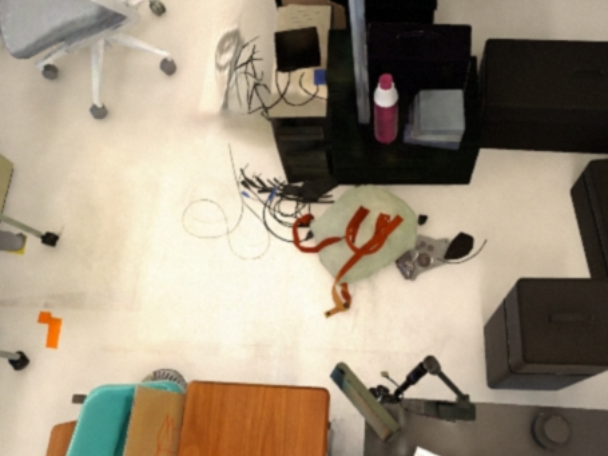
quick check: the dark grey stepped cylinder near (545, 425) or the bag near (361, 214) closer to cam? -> the dark grey stepped cylinder
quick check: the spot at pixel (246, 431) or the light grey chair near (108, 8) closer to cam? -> the spot at pixel (246, 431)
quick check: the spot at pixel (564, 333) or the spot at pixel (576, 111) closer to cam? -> the spot at pixel (564, 333)
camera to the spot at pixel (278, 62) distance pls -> roughly 6.6 feet
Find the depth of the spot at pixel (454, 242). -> roughly 7.4 feet
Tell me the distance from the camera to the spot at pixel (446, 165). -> roughly 7.0 feet
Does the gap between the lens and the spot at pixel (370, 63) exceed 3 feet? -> yep
